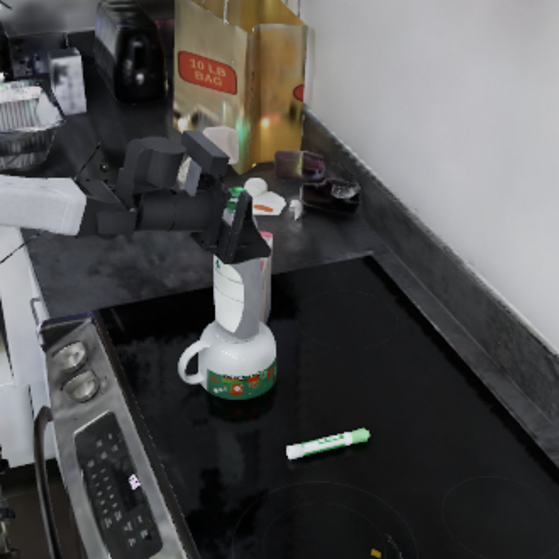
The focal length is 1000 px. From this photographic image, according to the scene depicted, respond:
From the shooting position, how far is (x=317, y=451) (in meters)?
1.40

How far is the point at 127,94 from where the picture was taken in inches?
94.44

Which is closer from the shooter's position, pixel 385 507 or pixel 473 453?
pixel 385 507

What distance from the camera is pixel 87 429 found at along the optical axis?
1487mm

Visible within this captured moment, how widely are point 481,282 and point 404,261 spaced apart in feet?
0.81

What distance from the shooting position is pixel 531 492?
4.460ft

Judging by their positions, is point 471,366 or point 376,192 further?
point 376,192

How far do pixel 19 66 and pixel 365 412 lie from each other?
4.968 ft

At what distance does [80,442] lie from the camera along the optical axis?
1472 mm

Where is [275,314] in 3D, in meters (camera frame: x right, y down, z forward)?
(-0.008, 0.059, 1.689)

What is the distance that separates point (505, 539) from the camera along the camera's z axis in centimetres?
128.8

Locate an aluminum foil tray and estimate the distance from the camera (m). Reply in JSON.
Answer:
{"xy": [21, 121], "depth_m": 2.296}

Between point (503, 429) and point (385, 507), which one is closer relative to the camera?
point (385, 507)

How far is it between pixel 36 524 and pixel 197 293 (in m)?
1.08

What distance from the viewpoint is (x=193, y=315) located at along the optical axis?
66.14 inches

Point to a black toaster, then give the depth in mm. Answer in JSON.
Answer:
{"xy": [131, 61], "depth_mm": 2362}

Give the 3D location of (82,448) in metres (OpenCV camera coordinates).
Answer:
(-0.292, 0.249, 1.464)

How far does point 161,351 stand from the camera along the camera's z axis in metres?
1.60

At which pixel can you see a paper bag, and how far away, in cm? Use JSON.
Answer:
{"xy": [231, 29], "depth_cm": 200.5}

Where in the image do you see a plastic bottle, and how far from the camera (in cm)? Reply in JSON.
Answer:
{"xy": [237, 290], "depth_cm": 142.9}

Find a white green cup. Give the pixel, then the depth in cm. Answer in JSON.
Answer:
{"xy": [224, 378], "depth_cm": 148.1}

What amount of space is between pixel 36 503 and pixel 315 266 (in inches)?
46.48
